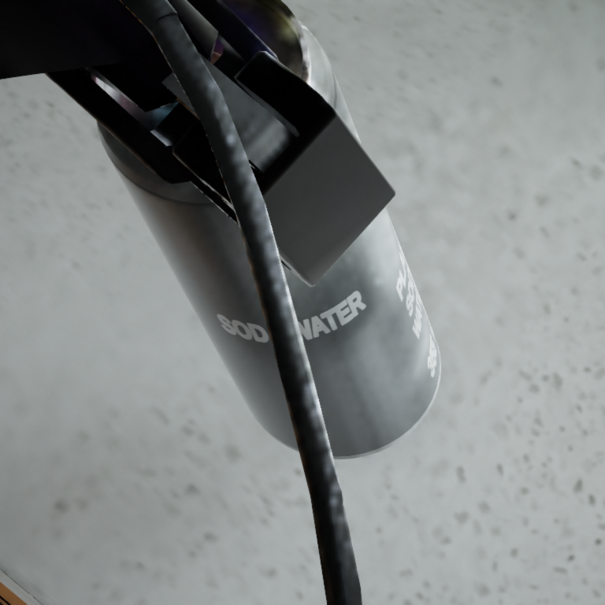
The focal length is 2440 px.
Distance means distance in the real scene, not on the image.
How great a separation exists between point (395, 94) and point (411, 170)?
28mm

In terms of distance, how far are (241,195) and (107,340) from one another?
14.22 inches

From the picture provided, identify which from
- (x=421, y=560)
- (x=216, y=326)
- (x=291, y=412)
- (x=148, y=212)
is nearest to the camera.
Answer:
(x=291, y=412)

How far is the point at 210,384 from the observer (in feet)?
2.390

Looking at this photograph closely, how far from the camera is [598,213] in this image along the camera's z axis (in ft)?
2.392

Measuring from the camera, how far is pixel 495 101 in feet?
2.471

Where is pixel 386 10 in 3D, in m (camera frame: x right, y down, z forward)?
(0.027, -0.093, 0.776)

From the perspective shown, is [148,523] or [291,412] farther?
[148,523]

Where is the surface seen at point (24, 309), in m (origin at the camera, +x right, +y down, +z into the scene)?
(-0.086, 0.002, 0.752)

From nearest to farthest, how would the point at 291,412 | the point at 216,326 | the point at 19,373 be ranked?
the point at 291,412 < the point at 216,326 < the point at 19,373

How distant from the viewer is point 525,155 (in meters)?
0.743

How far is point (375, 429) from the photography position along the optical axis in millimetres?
643

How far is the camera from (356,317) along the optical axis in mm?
595

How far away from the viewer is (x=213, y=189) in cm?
45.6

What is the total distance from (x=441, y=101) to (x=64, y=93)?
0.404 ft

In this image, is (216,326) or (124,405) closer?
(216,326)

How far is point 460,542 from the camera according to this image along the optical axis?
0.691 m

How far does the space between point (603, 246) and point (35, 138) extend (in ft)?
0.613

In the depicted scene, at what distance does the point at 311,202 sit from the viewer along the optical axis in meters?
0.473

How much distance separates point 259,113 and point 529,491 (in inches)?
10.42

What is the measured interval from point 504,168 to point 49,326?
14.7 cm

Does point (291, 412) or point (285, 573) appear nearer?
point (291, 412)

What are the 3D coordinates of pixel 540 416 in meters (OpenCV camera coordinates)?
(0.069, 0.033, 0.703)
